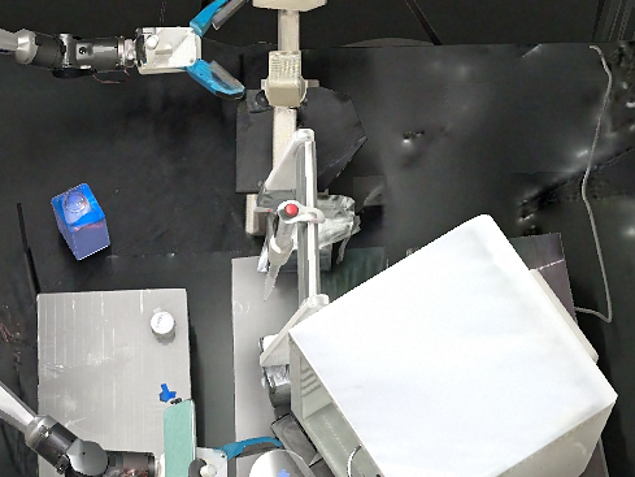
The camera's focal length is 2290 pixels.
Question: Please tell me the depth of the white pipette at column 288, row 209 as seen from the camera.
Answer: approx. 3.42 m

Question: Between the blue bottle at column 69, row 215 and the white incubator at column 487, row 421, which is nearer the lens?
Answer: the white incubator

Question: What's the camera's distance to the spot at pixel column 446, row 394?
Answer: approx. 3.24 m

Question: What's the extra depth of the spot at pixel column 48, row 38 beyond the spot at pixel column 400, row 269?
Answer: approx. 0.50 m

Question: Quick check: how far is the spot at pixel column 48, row 38 from the blue bottle at column 69, row 215?
Answer: approx. 0.30 m

Question: Need depth of the spot at pixel column 390, row 330 from the camera.
Answer: approx. 3.28 m

Question: Now find how far the spot at pixel column 390, row 330 is from the white pipette at column 288, row 209.
Answer: approx. 0.27 m

Question: From where this photo was taken, how far away is the spot at pixel column 285, row 394?
Answer: approx. 3.67 m

